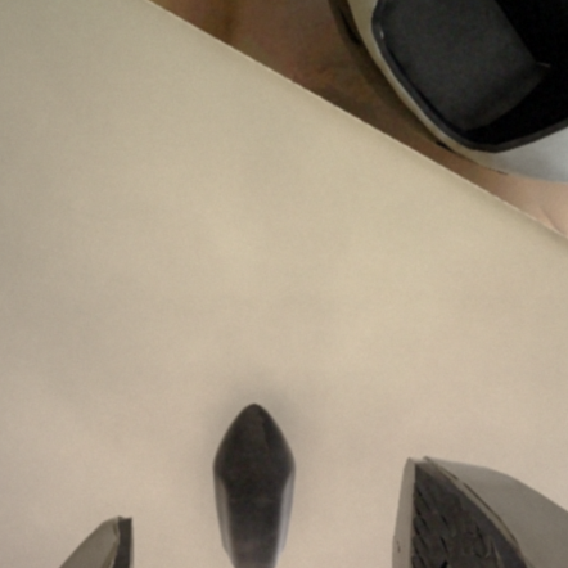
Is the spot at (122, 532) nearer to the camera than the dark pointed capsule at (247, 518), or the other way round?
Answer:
The spot at (122, 532)
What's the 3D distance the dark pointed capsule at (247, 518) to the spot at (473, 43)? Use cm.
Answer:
67.7 cm
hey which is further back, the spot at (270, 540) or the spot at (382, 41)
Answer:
The spot at (382, 41)
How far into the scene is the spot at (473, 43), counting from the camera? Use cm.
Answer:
58.4 cm
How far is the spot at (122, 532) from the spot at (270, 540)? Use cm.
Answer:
4.1 cm
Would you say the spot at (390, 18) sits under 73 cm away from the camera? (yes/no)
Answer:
Yes
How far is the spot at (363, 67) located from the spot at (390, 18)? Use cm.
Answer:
7.7 cm
